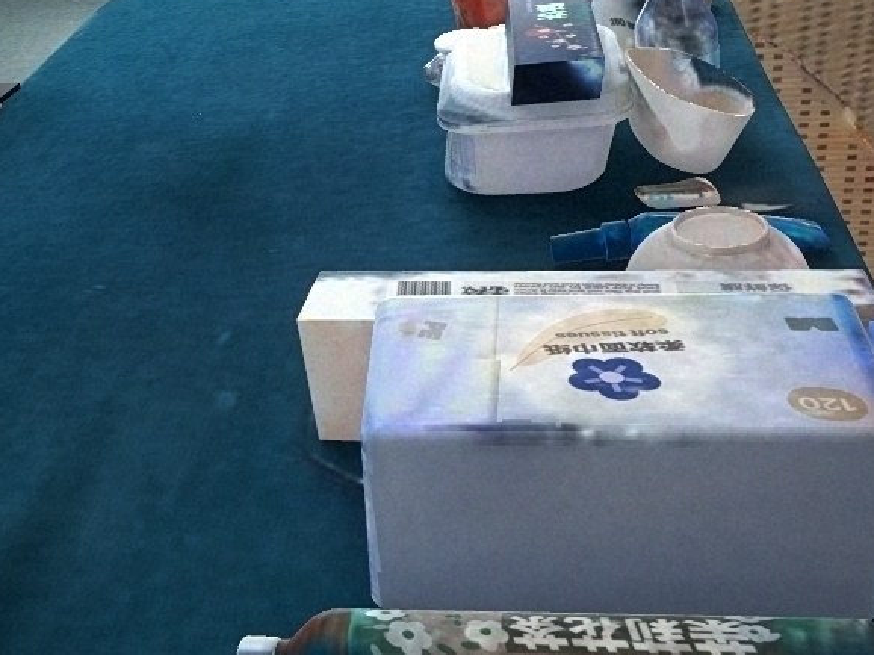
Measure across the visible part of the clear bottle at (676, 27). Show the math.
Actual span: about 5.8 cm
Opposite edges: (635, 29), (716, 26)
Apparent span = sqrt((716 - 635)^2 + (29 - 26)^2) = 81 px
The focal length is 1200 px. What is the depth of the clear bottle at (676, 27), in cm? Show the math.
Depth = focal length * actual span / apparent span = 1200 * 5.8 / 81 = 85.9 cm
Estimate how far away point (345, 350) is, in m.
0.599
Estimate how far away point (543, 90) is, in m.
0.795
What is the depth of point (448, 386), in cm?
48.6
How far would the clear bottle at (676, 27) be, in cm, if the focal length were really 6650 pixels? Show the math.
Depth = focal length * actual span / apparent span = 6650 * 5.8 / 81 = 476.2 cm
